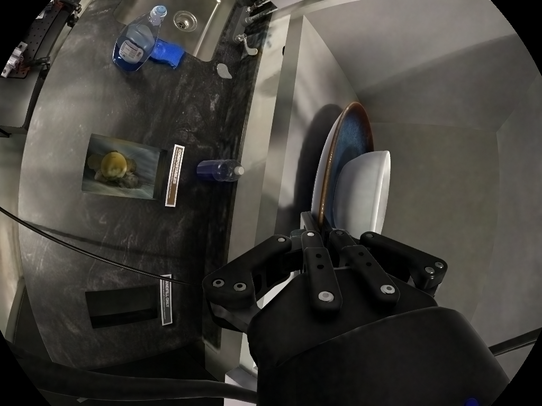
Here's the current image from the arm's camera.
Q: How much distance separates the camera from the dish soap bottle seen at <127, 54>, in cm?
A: Approx. 30.8 cm
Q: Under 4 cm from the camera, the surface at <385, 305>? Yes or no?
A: No
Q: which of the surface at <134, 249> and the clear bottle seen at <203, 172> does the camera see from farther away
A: The clear bottle seen at <203, 172>
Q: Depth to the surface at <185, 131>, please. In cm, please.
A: Approx. 56.2 cm
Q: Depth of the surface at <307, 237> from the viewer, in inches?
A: Approx. 4.7 in
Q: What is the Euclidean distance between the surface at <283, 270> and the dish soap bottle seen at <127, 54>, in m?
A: Approx. 0.552 m
